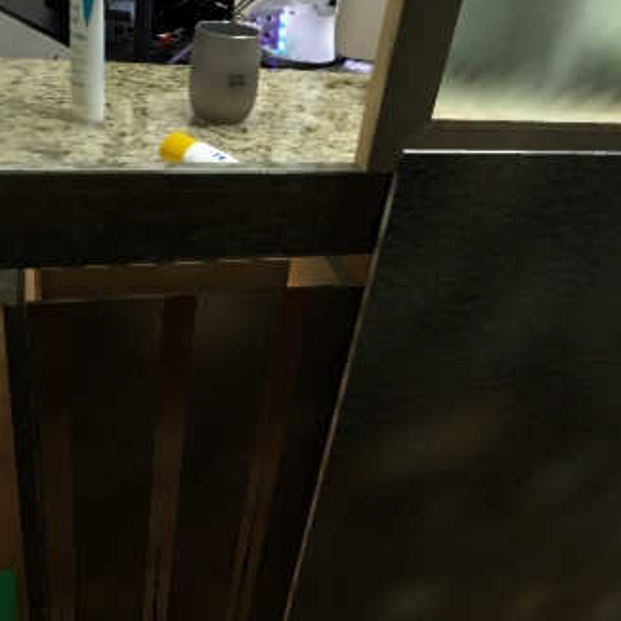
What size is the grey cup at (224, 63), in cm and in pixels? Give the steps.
Actual size ≈ 13.3 cm
Edge pixels: (220, 125), (228, 21)
Apparent size = √((228 - 220)² + (125 - 21)²) = 104 px
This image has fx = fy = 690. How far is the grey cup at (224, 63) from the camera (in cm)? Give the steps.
Distance = focal length × actual size / apparent size = 690 × 13.3 / 104 = 88.2 cm
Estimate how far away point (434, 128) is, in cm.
56.9
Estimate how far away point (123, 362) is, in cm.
61.7
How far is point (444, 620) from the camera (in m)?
1.038
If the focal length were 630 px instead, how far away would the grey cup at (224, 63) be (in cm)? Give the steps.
Distance = focal length × actual size / apparent size = 630 × 13.3 / 104 = 80.6 cm
